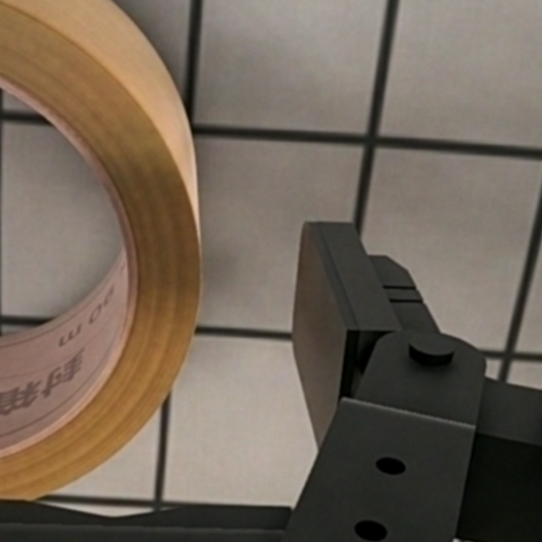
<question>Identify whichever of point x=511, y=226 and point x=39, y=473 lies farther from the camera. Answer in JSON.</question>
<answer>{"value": "point x=511, y=226"}</answer>
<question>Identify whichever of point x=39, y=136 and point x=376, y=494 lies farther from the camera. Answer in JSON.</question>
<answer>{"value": "point x=39, y=136"}</answer>
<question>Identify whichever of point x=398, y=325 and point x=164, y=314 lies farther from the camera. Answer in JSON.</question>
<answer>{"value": "point x=164, y=314"}</answer>
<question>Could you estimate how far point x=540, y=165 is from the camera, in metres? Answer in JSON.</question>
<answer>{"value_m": 0.223}</answer>
